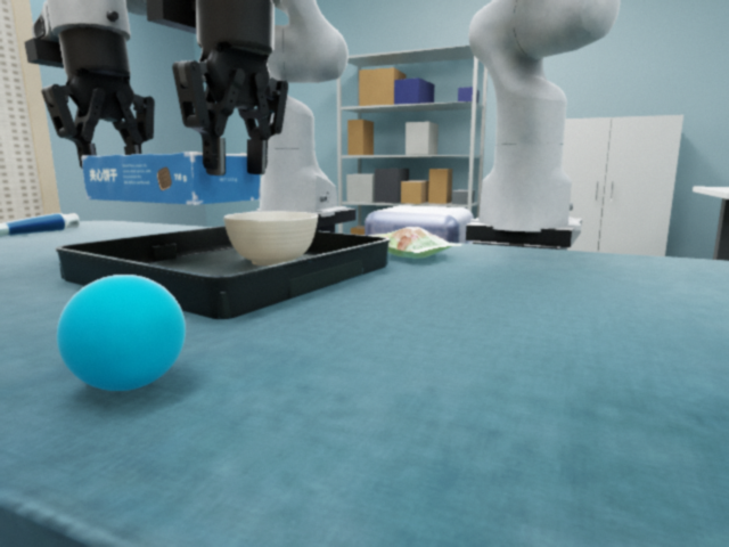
[request] farther from camera: the surface at 310,57 than the surface at 96,369?
[reply] yep
[request] Distance of the blue ball at 141,335 from camera < 50 cm?
[reply] yep
[request] Looking at this photo, would you say the surface at 308,194 is nearer to the camera than the cream bowl at 250,239?
[reply] nope
[request] What's the z-distance of the surface at 238,179 from the camera? Tell me briefly.
[reply] Around 54.3 cm.
